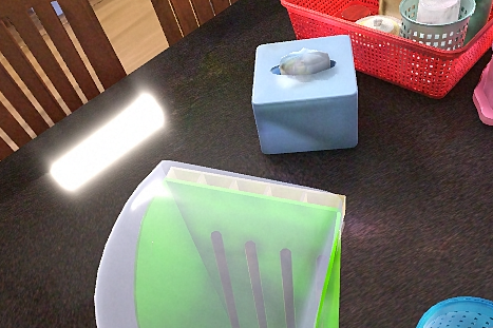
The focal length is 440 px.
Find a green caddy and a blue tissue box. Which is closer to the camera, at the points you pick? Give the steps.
Green caddy: pixel (212, 262), depth ≈ 18.6 cm
Blue tissue box: pixel (292, 109), depth ≈ 55.8 cm
Depths: 18.6 < 55.8
Closer to the camera: green caddy
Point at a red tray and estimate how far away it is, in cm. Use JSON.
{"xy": [468, 54], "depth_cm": 59.4}
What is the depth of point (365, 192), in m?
0.558
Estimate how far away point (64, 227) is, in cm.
60.9
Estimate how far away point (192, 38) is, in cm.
84.9
